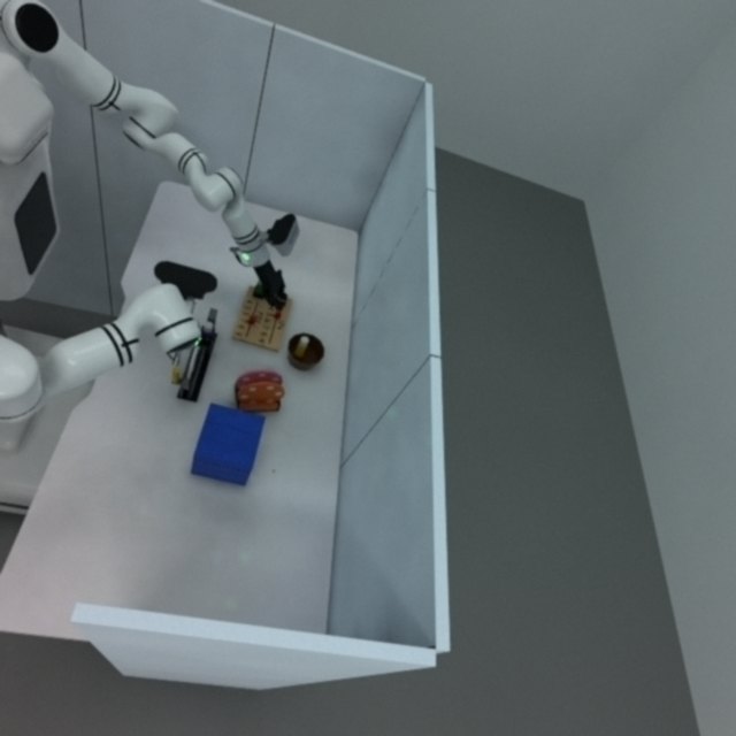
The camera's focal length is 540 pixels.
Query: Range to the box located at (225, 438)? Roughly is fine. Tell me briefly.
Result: From the lens, the box located at (225, 438) is about 1.1 m away.
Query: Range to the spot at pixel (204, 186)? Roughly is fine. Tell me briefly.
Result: From the lens, the spot at pixel (204, 186) is about 1.0 m away.
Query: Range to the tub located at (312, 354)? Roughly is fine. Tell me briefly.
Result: From the lens, the tub located at (312, 354) is about 1.4 m away.
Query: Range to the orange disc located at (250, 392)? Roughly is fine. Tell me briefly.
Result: From the lens, the orange disc located at (250, 392) is about 1.2 m away.
